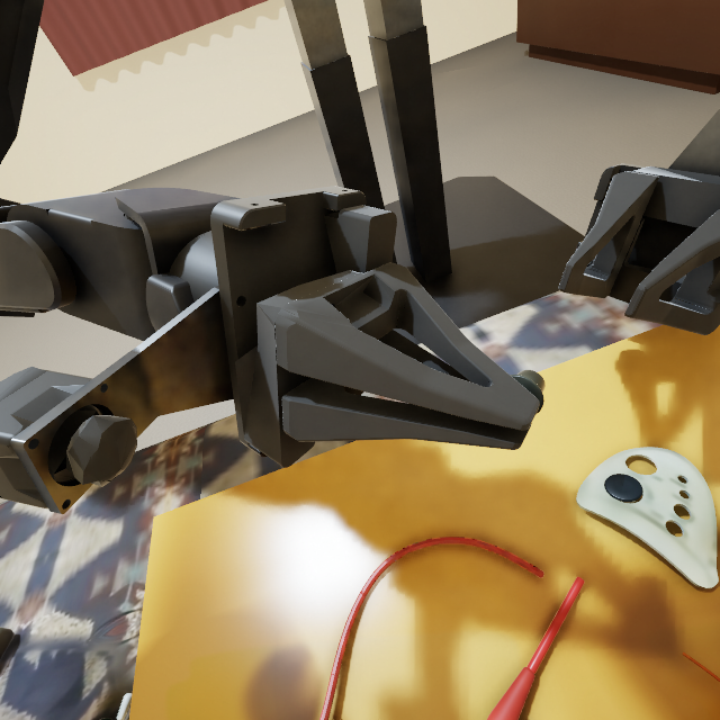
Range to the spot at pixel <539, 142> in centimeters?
about 148.0cm
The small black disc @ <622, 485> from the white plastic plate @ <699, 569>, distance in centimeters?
about 4.5cm
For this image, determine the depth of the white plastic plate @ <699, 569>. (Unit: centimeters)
about 18.2cm
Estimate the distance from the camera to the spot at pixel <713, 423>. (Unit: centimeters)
about 22.9cm
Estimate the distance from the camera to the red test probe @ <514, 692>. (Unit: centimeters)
about 16.9cm
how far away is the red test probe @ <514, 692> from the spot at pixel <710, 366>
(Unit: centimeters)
about 23.2cm
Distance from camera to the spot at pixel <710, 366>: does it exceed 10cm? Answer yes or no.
yes
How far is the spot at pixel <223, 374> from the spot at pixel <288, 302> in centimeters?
about 4.5cm
